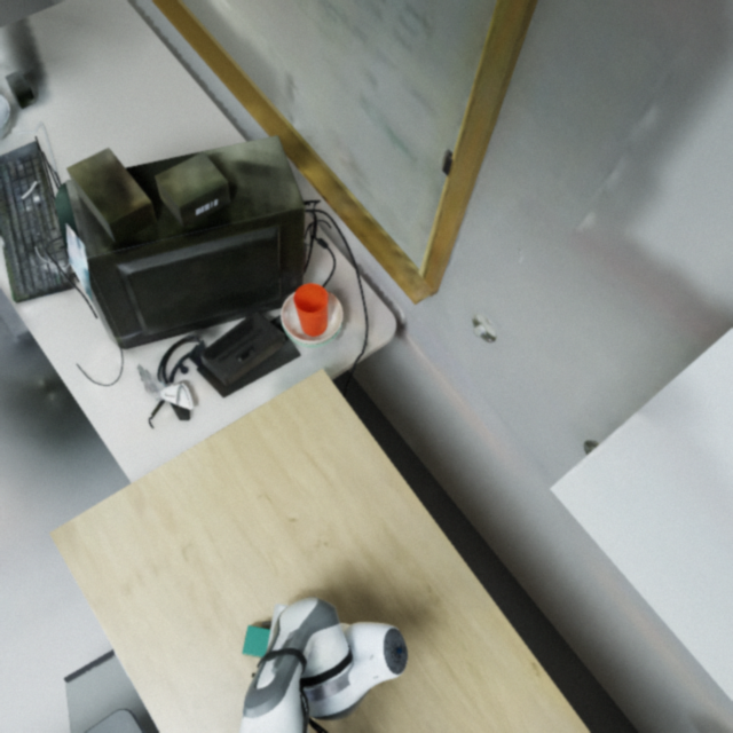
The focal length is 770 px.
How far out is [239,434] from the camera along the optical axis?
1.635 meters

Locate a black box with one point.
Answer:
(245,353)

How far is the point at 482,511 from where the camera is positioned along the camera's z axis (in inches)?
93.44

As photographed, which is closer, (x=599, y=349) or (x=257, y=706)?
(x=257, y=706)

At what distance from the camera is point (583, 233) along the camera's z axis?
49.63 inches

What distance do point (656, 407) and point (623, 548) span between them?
1.056 ft

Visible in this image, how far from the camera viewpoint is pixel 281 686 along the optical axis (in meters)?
1.009

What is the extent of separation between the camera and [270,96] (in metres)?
1.949

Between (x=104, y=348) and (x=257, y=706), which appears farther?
(x=104, y=348)

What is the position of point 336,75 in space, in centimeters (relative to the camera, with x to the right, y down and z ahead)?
(-6.4, -61.1, 161.9)

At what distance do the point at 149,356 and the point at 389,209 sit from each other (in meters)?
0.682

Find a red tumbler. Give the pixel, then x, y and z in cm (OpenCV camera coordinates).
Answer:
[315, 323], at (-12.1, -10.2, 183.9)

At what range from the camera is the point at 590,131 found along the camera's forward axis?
1123 millimetres

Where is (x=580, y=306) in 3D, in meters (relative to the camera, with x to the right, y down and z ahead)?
(0.381, -0.107, 1.379)

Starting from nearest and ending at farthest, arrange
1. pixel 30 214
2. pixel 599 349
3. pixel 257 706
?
1. pixel 257 706
2. pixel 599 349
3. pixel 30 214

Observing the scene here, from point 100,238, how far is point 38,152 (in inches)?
28.69

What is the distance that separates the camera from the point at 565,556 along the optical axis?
6.703 feet

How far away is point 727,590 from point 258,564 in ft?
2.953

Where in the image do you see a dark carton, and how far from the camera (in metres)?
(101, 173), 1.495 metres

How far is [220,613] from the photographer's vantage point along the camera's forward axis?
1483mm
